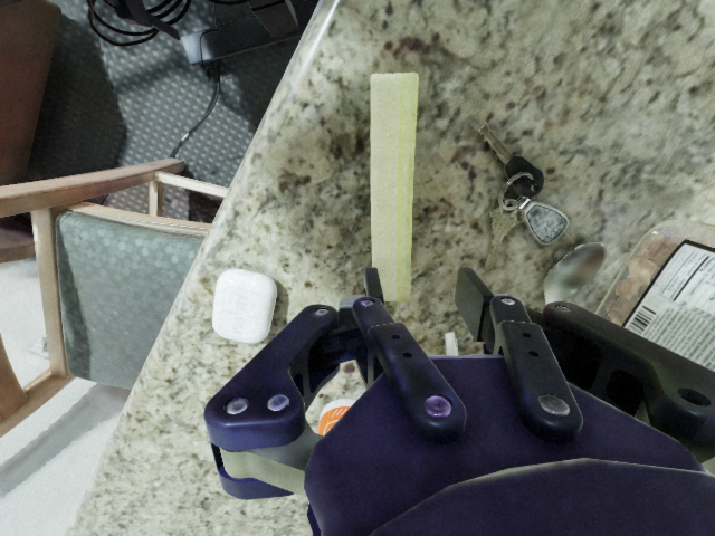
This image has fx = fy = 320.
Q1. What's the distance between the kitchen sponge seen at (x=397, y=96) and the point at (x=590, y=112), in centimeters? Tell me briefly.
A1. Estimated: 15.1 centimeters.

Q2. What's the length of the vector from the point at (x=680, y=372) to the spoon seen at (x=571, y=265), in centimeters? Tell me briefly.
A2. Best guess: 17.9 centimeters.

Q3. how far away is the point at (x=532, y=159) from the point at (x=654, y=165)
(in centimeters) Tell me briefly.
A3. It's about 8.6 centimeters.

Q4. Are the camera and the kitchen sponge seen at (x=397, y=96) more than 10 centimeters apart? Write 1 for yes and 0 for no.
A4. 1

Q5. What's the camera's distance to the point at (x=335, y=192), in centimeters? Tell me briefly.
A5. About 22.8 centimeters from the camera.

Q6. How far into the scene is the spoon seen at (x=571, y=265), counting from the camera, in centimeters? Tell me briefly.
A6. It's 24.5 centimeters away.

